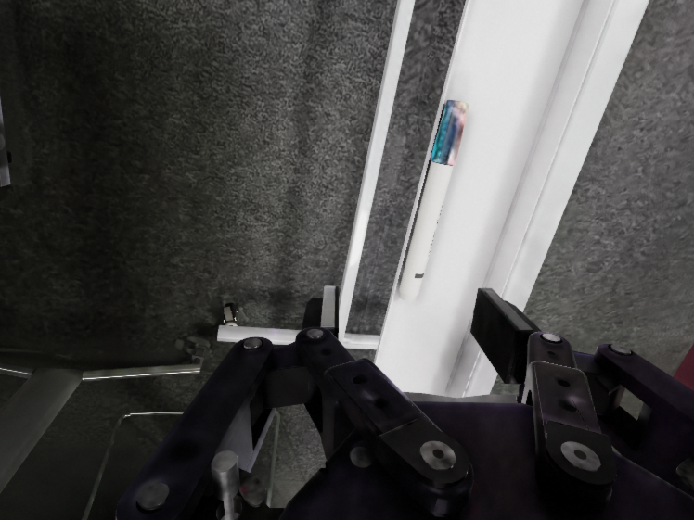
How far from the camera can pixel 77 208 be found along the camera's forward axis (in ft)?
2.727

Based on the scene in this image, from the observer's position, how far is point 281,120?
832 mm

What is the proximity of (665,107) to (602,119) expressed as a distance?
18.1 centimetres

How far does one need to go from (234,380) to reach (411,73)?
88.9cm

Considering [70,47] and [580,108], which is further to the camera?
[70,47]

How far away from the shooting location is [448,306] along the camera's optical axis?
291 mm

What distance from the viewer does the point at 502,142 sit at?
9.76 inches

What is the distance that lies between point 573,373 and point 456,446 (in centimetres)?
4.7

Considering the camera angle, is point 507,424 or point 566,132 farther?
point 566,132

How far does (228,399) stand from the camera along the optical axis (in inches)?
3.51

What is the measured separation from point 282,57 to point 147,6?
0.866ft

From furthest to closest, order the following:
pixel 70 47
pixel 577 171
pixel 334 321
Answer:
pixel 70 47, pixel 577 171, pixel 334 321

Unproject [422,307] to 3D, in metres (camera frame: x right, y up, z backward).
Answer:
(0.059, -0.037, -0.288)

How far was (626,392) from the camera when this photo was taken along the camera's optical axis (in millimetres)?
1390

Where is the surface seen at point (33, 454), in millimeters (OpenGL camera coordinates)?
(-904, -563, -1062)

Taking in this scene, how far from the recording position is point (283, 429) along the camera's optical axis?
1181 millimetres

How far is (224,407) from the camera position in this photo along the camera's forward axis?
0.284 feet
